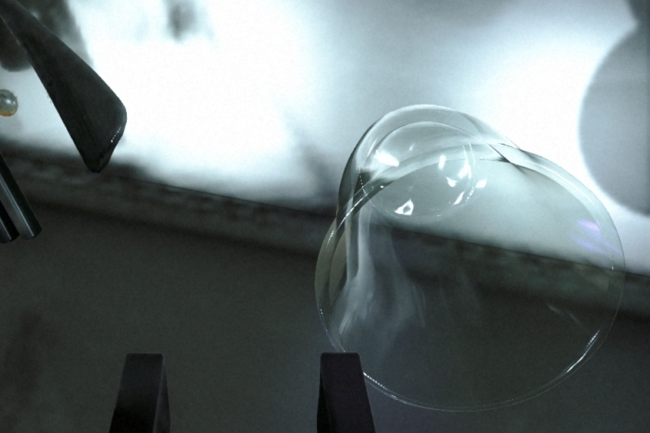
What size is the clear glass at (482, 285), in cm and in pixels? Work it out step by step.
True size ≈ 9.0 cm
Opposite edges: (337, 200), (595, 352)
Size in pixels = sqrt((595 - 337)^2 + (352 - 200)^2) = 299 px
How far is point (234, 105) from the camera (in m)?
0.304
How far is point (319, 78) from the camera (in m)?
0.295
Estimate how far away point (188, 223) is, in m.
0.317
